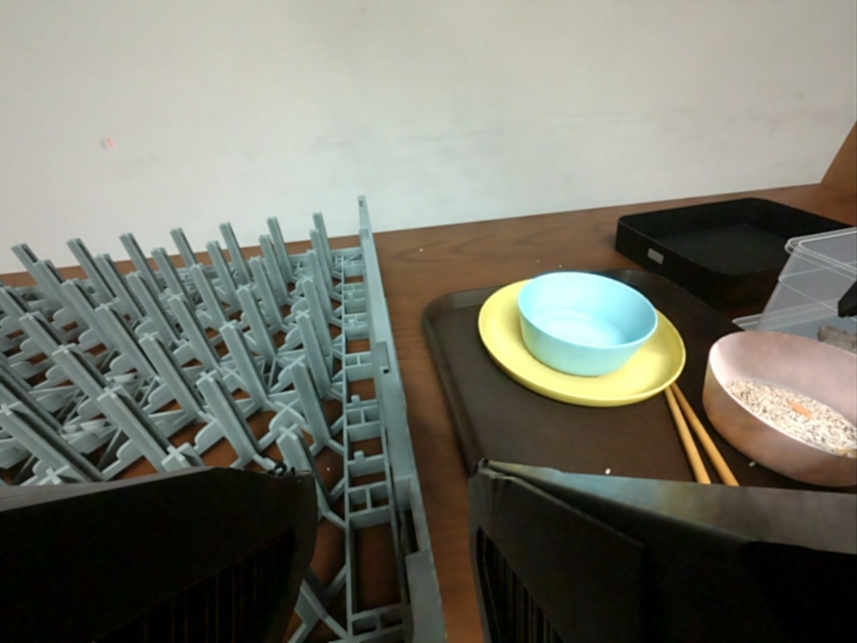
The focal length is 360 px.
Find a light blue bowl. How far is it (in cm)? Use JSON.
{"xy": [598, 326], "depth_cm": 37.5}
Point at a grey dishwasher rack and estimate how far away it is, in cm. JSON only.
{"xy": [251, 282], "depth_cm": 45.9}
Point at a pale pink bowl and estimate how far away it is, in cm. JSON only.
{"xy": [736, 353], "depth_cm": 30.1}
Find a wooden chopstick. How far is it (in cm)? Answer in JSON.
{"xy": [689, 451], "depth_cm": 25.8}
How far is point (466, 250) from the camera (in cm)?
55.1
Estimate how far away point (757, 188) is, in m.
0.72
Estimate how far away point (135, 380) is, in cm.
32.6
